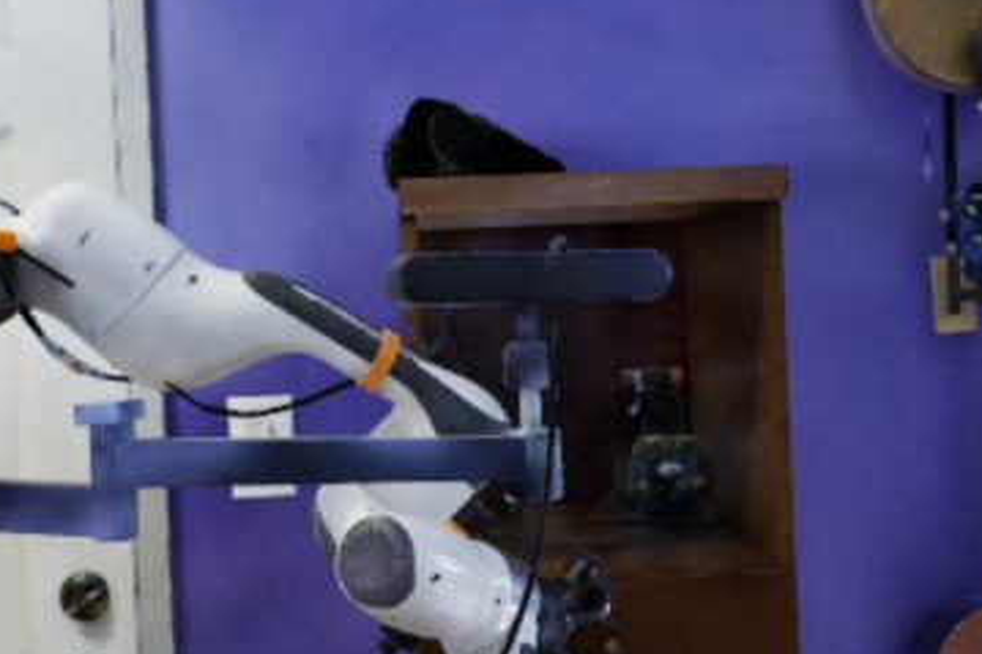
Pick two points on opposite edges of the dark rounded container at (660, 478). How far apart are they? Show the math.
Physical size ≈ 9.7 cm
Opposite edges: (626, 478), (713, 478)
Size in the image = 713 - 626 = 87 px
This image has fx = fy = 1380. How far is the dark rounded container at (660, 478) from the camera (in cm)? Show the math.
Depth = focal length * physical size / size in the image = 1380 * 9.7 / 87 = 153.9 cm
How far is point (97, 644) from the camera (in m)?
1.718
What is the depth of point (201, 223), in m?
1.722
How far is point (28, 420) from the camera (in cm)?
171.4
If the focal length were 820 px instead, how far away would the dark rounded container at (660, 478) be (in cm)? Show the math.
Depth = focal length * physical size / size in the image = 820 * 9.7 / 87 = 91.4 cm
